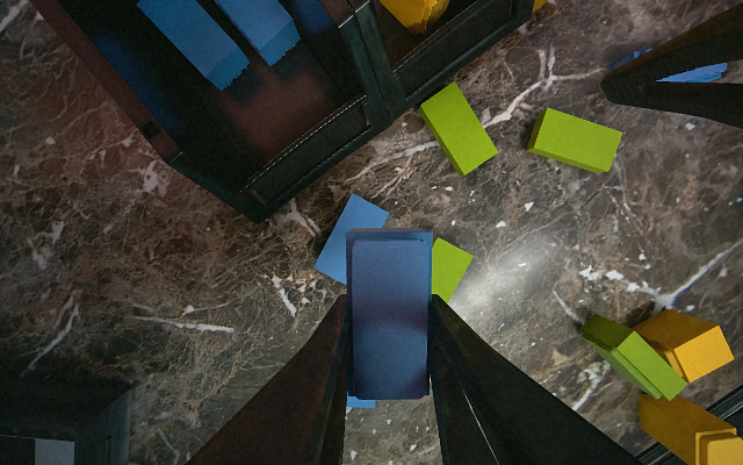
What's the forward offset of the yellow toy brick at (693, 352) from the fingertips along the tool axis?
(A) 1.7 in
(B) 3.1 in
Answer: (A) 1.7 in
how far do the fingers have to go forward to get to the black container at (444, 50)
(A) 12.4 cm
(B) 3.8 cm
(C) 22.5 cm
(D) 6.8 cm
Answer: (A) 12.4 cm
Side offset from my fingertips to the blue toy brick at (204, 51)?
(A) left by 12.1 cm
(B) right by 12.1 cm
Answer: (A) left by 12.1 cm
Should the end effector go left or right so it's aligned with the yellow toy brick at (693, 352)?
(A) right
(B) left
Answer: (A) right
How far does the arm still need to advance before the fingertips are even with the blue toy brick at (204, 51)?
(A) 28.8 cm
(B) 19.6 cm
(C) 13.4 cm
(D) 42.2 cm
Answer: (C) 13.4 cm
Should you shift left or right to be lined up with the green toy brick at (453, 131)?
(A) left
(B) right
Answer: (B) right
